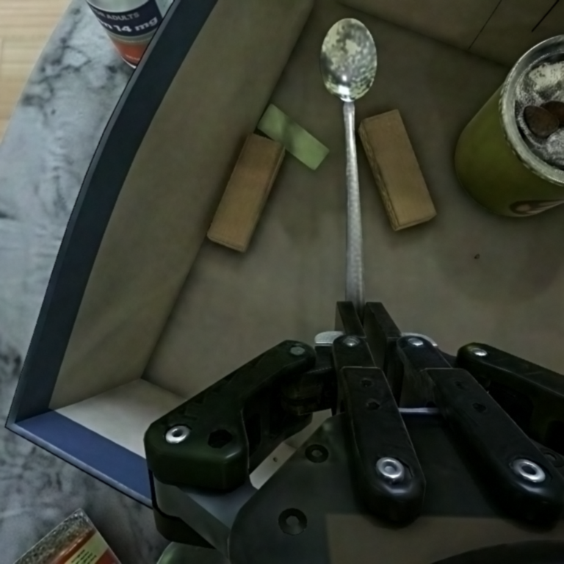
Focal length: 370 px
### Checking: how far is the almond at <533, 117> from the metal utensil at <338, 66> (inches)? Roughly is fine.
4 in

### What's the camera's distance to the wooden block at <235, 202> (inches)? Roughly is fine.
9 in

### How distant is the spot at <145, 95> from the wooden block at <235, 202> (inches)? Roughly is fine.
4 in

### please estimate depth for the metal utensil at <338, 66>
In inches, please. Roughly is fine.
8 in

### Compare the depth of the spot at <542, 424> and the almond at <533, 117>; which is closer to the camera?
the spot at <542, 424>

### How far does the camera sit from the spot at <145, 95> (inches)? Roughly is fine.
6 in

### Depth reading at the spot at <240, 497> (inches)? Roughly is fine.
3 in

